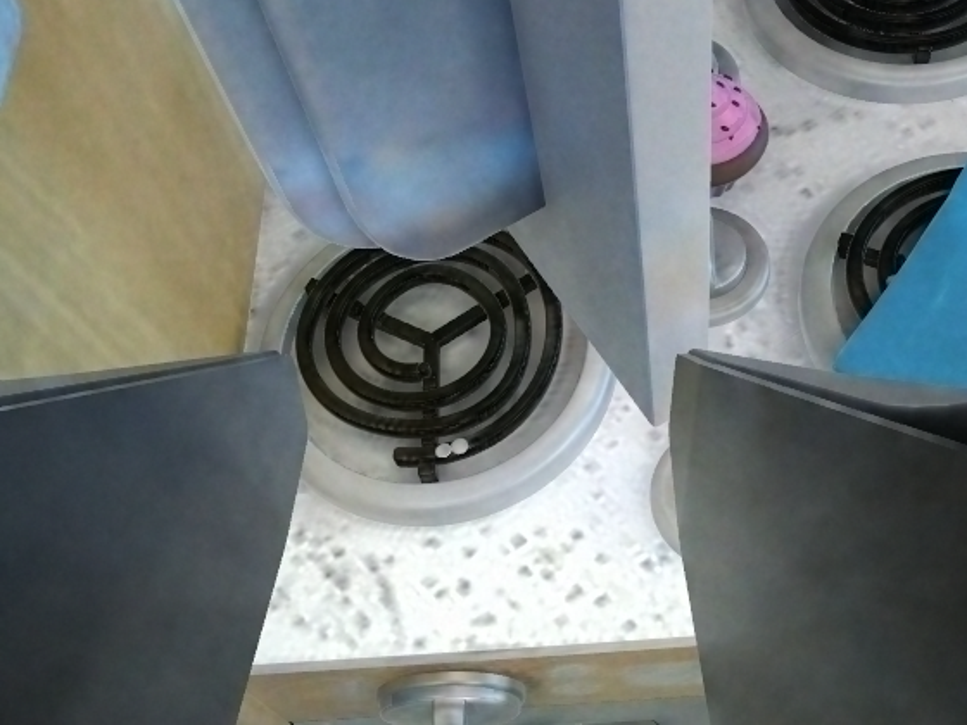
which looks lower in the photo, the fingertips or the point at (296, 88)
The fingertips
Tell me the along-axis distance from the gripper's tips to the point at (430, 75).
~0.7 inches
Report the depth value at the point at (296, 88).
~4.2 inches
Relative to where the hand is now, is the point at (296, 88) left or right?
Left
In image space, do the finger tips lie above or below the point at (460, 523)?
Above
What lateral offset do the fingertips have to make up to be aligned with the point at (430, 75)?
0.2 inches left
